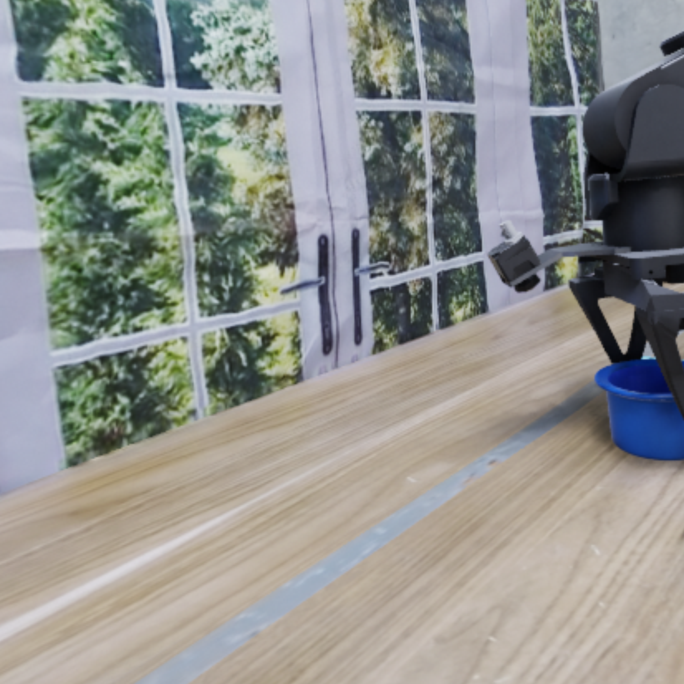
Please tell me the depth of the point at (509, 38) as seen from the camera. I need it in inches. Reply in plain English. The point at (509, 38) sits about 35.2 inches away.
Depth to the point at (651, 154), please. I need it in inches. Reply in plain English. Its depth is about 14.6 inches.
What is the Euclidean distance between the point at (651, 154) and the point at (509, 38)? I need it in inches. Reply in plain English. Straight line: 24.5 inches.
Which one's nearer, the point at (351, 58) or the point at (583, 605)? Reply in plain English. The point at (583, 605) is nearer.
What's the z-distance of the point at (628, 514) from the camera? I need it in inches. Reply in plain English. Looks like 14.7 inches.
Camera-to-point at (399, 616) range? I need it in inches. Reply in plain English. Approximately 12.7 inches.
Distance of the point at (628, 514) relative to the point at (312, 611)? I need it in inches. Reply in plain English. Somewhere around 7.0 inches.
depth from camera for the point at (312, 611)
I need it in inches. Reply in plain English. 13.2 inches.
